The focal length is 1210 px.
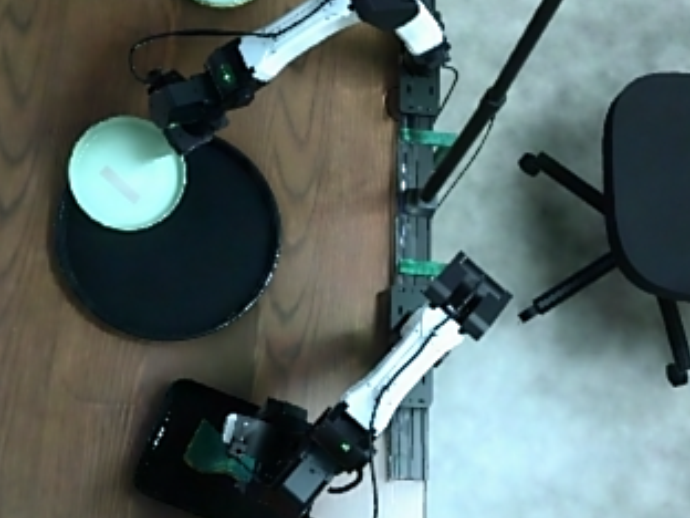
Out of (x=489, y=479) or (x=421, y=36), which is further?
(x=489, y=479)

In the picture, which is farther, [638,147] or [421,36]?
[638,147]

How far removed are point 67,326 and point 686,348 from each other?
4.890ft

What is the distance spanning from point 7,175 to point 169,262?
300 millimetres

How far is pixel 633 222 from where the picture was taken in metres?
2.41

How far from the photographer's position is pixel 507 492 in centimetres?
271.2

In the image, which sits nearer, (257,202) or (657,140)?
(257,202)

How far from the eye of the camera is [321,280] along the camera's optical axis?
2.00 meters

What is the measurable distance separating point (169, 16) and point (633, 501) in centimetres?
150.9

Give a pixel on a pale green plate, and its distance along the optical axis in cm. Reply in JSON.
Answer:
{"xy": [133, 184], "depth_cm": 195.3}

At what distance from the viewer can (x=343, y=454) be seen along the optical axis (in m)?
1.56

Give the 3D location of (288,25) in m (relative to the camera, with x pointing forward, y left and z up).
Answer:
(1.695, 0.079, 0.329)

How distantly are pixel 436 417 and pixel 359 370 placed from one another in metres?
0.81

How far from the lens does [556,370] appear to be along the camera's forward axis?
2.81m

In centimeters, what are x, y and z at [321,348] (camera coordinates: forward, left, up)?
(196.5, 3.8, -14.5)

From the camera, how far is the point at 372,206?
204.8cm

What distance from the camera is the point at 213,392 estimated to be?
6.175 ft

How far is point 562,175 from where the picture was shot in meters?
2.84
